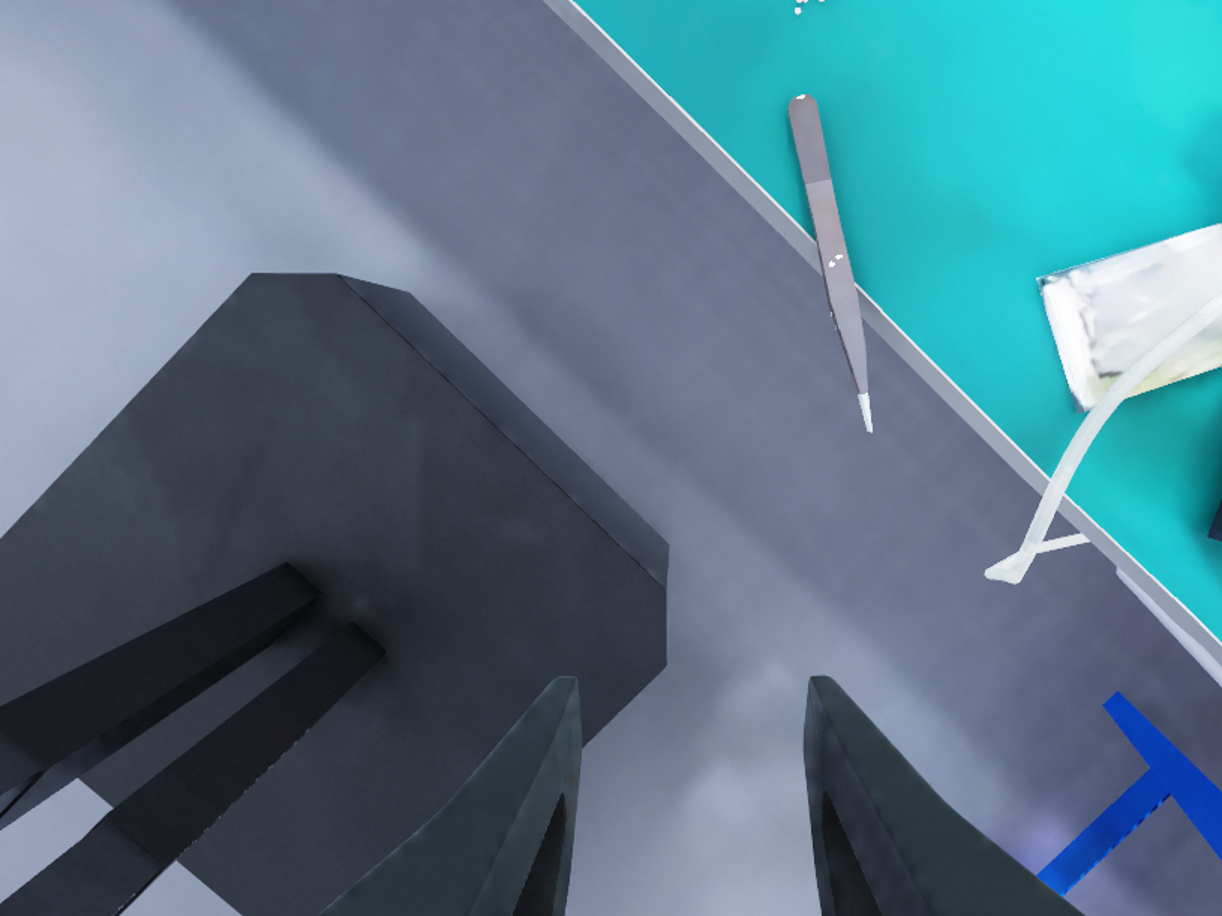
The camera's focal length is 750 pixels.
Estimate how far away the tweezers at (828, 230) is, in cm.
26.3
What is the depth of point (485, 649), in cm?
82.2
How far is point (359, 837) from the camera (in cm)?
84.0
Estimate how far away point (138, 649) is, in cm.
57.5
